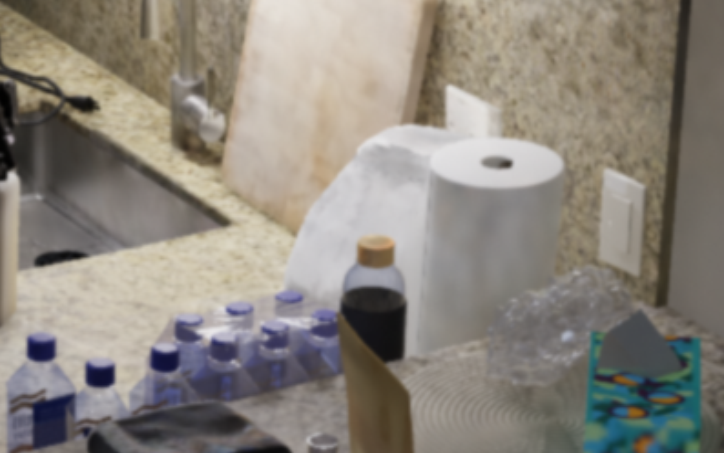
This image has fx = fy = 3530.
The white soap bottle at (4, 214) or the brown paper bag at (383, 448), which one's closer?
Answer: The brown paper bag.
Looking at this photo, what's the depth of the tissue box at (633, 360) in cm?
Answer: Roughly 358 centimeters.
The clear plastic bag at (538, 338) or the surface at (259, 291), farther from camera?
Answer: The surface at (259, 291).
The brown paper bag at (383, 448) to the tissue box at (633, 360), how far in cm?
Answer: Roughly 30 centimeters.
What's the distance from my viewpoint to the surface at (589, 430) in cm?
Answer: Roughly 356 centimeters.
